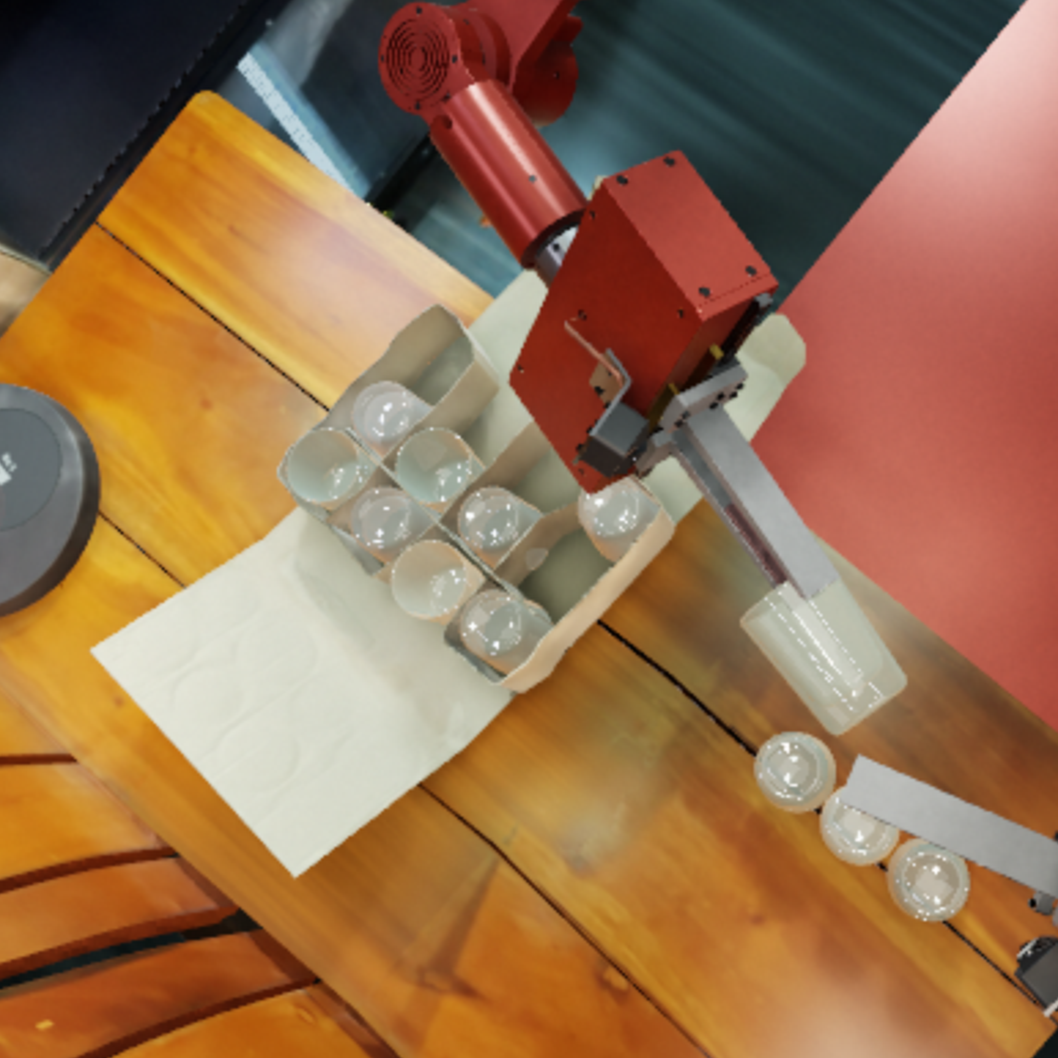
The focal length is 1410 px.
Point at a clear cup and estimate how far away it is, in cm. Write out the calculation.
Location: (793, 768)
Opposite edges: (767, 799), (824, 743)
Apparent span = √((824 - 767)² + (799 - 743)²) = 80 px
Physical span ≈ 5.0 cm
Distance from the camera = focal length × physical span / apparent span = 1410 × 5.0 / 80 = 88.1 cm
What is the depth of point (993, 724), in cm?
87.2
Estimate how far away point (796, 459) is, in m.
1.10
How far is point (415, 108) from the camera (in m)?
0.67
